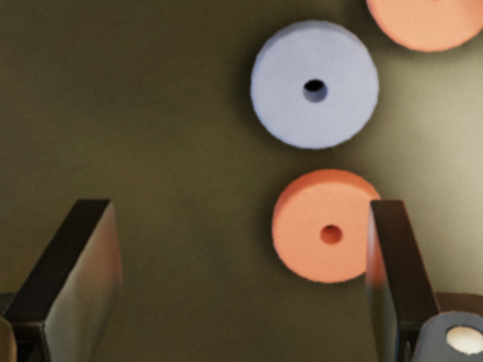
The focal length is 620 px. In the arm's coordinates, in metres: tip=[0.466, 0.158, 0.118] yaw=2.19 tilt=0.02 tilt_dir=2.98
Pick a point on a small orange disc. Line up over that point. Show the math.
Small orange disc: pixel (293, 211)
Spot straight below the gripper: (257, 117)
Offset right in the image ~ 0.012 m
Offset up in the image ~ -0.027 m
Image right, in the arm's axes = (cos(yaw), sin(yaw)) = (cos(2.19), sin(2.19)) = (-0.580, 0.814)
Image up, in the arm's axes = (-sin(yaw), cos(yaw)) = (-0.814, -0.580)
Move = offset right * image right + offset up * image up = 0.012 * (-0.580, 0.814) + (-0.027) * (-0.814, -0.580) = (0.015, 0.025) m
Target = tip + move = (0.466, 0.158) + (0.015, 0.025) = (0.481, 0.183) m
Length of the move = sqrt(0.015**2 + 0.025**2) = 0.029 m
Lined up to begin with (within 0.02 m)? 0.029 >= 0.02, so no
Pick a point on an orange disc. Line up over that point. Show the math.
Orange disc: pixel (425, 27)
Spot straight below the gripper: (257, 117)
Offset right in the image ~ 0.048 m
Offset up in the image ~ 0.031 m
Image right, in the arm's axes = (cos(yaw), sin(yaw)) = (cos(2.19), sin(2.19)) = (-0.580, 0.814)
Image up, in the arm's axes = (-sin(yaw), cos(yaw)) = (-0.814, -0.580)
Move = offset right * image right + offset up * image up = 0.048 * (-0.580, 0.814) + 0.031 * (-0.814, -0.580) = (-0.053, 0.021) m
Target = tip + move = (0.466, 0.158) + (-0.053, 0.021) = (0.413, 0.179) m
Length of the move = sqrt((-0.053)**2 + 0.021**2) = 0.057 m
Lined up to begin with (within 0.02 m)? 0.057 >= 0.02, so no
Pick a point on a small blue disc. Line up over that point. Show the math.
Small blue disc: pixel (283, 65)
Spot straight below the gripper: (257, 117)
Offset right in the image ~ 0.008 m
Offset up in the image ~ 0.020 m
Image right, in the arm's axes = (cos(yaw), sin(yaw)) = (cos(2.19), sin(2.19)) = (-0.580, 0.814)
Image up, in the arm's axes = (-sin(yaw), cos(yaw)) = (-0.814, -0.580)
Move = offset right * image right + offset up * image up = 0.008 * (-0.580, 0.814) + 0.020 * (-0.814, -0.580) = (-0.021, -0.005) m
Target = tip + move = (0.466, 0.158) + (-0.021, -0.005) = (0.445, 0.153) m
Length of the move = sqrt((-0.021)**2 + (-0.005)**2) = 0.022 m
Lined up to begin with (within 0.02 m)? 0.022 >= 0.02, so no
